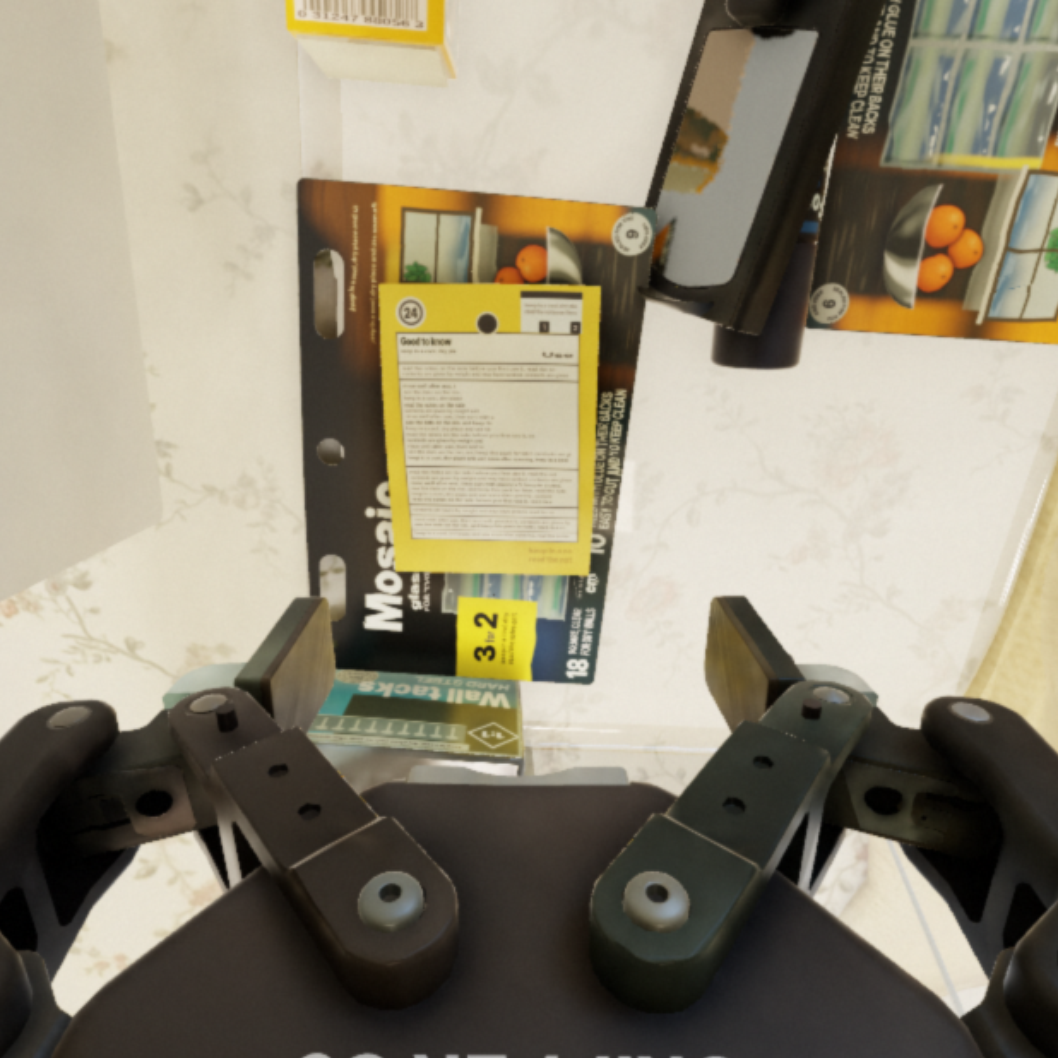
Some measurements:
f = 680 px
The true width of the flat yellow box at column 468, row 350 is 7.9 cm.
